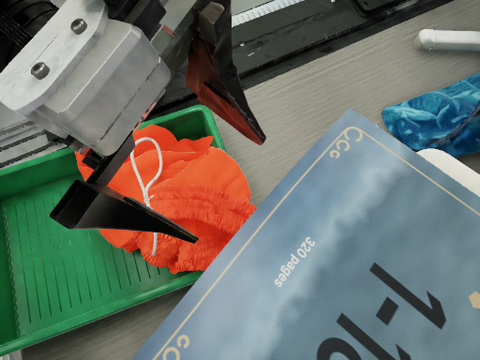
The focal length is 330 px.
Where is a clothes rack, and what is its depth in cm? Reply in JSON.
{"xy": [469, 46], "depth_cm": 59.8}
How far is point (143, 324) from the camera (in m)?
0.466
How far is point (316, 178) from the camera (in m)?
0.143
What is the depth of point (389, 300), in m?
0.125
